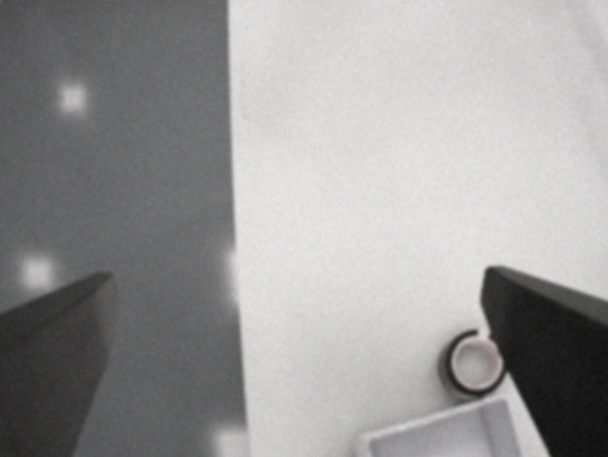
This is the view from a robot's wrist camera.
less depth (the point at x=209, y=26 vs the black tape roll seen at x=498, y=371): the black tape roll seen at x=498, y=371
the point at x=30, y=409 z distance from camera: 6.8 centimeters
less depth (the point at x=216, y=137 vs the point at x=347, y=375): the point at x=347, y=375
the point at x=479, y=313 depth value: 39.6 centimeters
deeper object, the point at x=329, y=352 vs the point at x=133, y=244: the point at x=133, y=244
